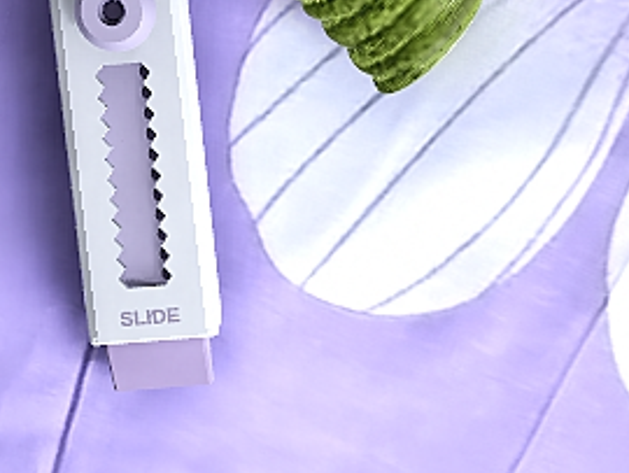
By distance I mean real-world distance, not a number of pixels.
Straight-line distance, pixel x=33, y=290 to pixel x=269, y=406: 4.7 centimetres.
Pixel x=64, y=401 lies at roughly 25.5 centimetres from the camera.
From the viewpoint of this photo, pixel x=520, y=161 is 24.6 centimetres away.
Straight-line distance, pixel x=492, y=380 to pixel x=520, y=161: 4.0 centimetres.
